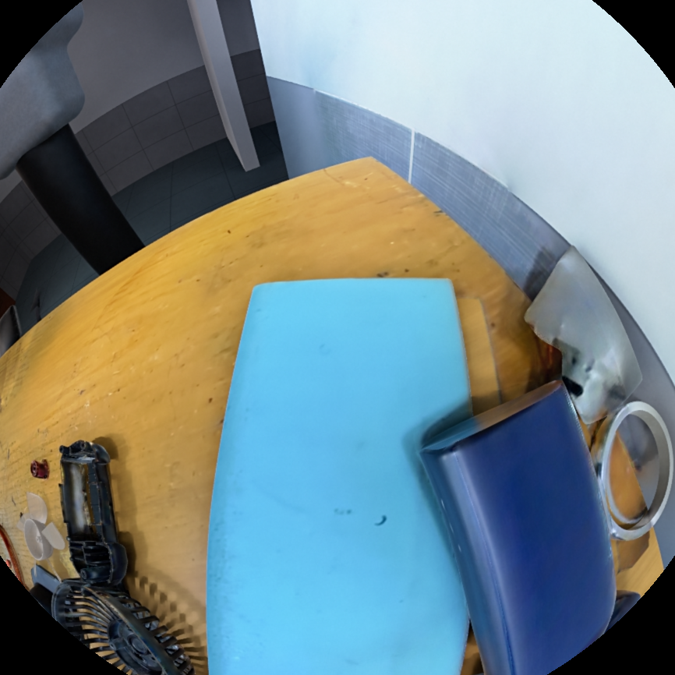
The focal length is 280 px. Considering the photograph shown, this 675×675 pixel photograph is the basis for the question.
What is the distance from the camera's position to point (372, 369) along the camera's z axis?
8.4 centimetres

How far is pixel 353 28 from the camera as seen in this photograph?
136 millimetres

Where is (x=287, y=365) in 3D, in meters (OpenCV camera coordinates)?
(-0.016, 0.009, 0.087)

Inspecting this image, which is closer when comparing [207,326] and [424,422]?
[424,422]

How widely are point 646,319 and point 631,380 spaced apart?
0.101ft

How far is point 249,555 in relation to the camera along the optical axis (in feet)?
0.198

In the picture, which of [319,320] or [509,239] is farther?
[509,239]

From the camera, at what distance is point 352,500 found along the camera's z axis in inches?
2.64

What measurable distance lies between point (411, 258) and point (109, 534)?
19.1 centimetres

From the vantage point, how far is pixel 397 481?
6.8 cm

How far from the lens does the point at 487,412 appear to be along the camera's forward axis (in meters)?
0.072

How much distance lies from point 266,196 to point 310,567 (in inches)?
7.89

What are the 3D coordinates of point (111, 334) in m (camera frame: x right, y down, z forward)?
(-0.134, 0.000, 0.130)

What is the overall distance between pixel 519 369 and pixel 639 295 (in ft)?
0.242

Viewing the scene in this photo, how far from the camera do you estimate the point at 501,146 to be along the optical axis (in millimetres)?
112

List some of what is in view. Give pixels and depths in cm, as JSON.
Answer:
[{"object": "translucent grey sheet", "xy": [584, 312], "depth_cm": 7.7}, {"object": "dark blue box", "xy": [530, 532], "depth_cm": 4.0}, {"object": "black fan housing", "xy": [103, 508], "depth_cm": 7.3}, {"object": "white ring", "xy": [609, 429], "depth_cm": 7.4}]

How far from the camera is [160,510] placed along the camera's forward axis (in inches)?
3.39

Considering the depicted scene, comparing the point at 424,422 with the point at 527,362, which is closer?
the point at 424,422
